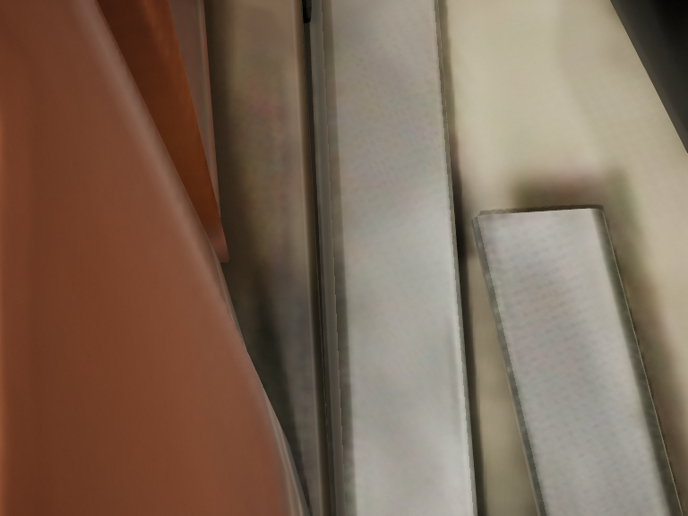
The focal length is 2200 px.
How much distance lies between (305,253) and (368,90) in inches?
1.55

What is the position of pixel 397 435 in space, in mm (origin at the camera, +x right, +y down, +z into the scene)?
(11, 36, 445)

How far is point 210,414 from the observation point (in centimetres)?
37.7

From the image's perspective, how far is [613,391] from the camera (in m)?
0.459

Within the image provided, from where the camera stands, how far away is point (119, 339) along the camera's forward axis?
33.6 cm

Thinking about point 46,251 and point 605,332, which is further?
point 605,332

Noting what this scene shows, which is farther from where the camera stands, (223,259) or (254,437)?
(223,259)

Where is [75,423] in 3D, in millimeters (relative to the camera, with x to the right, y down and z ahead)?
(-38, 23, 310)

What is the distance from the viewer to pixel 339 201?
0.470 metres

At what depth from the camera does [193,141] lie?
1.464 ft

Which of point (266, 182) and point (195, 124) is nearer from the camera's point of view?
point (195, 124)

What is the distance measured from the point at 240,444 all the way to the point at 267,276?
0.084 meters

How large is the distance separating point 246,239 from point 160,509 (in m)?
0.143

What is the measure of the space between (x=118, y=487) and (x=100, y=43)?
88 mm

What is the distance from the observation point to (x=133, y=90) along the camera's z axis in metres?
0.422

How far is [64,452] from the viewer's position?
11.88 inches

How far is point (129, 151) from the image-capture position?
36.5 cm

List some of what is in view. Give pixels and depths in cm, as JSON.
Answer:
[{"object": "short narrow tube", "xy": [553, 333], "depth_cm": 46.5}]
